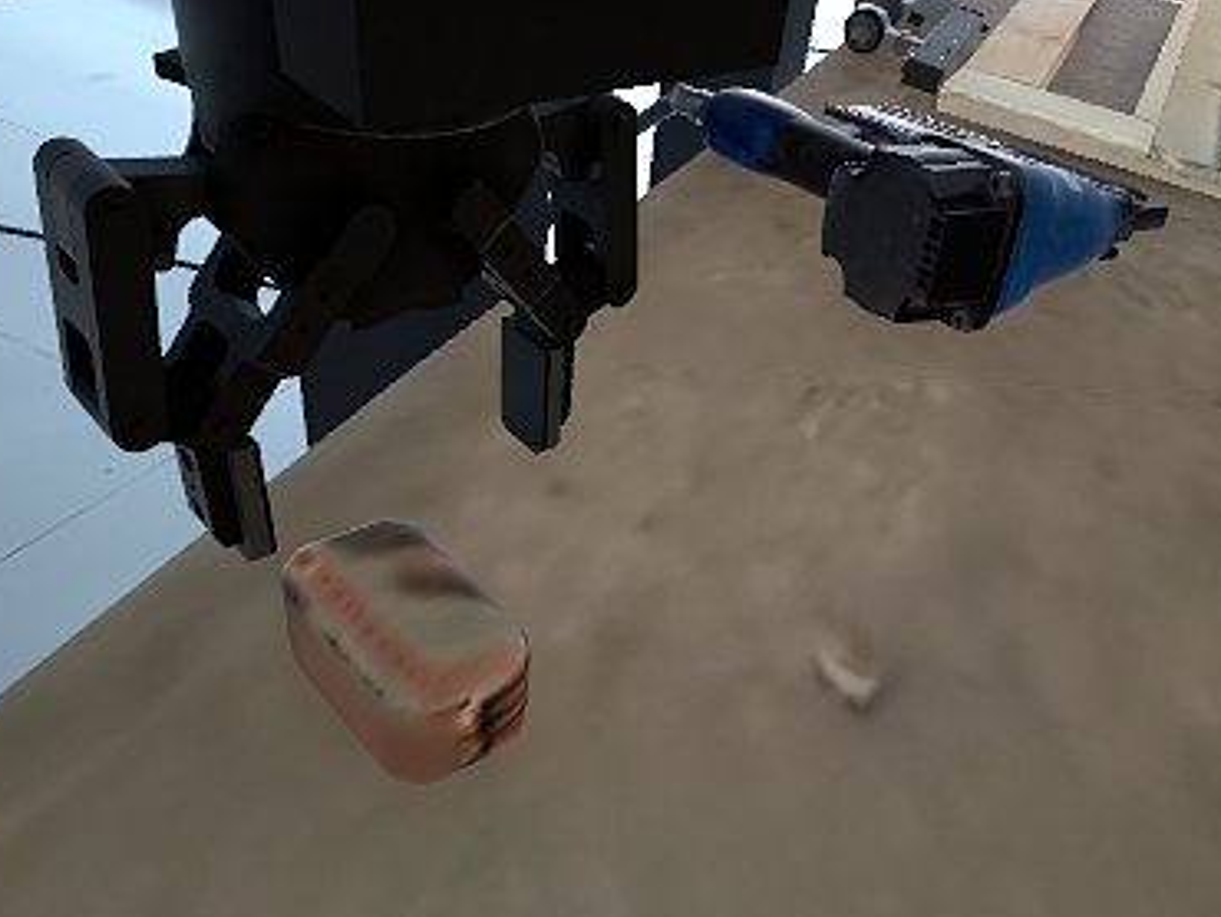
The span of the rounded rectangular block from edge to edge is 0.062 m.
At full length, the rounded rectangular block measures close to 0.087 m.
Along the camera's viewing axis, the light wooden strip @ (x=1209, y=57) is 1.104 m out.
